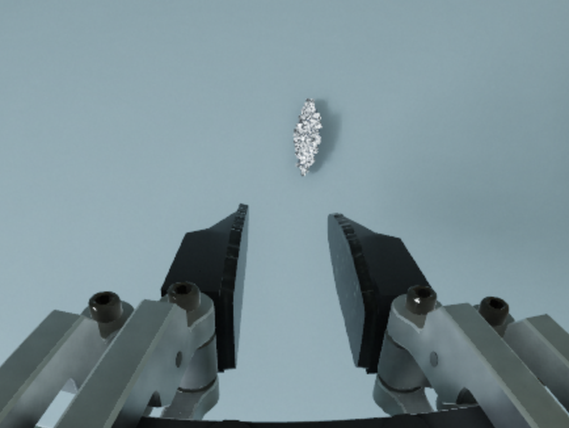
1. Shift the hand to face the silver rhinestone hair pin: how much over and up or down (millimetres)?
11 to the right and 13 up
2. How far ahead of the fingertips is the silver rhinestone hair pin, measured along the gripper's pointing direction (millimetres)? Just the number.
85
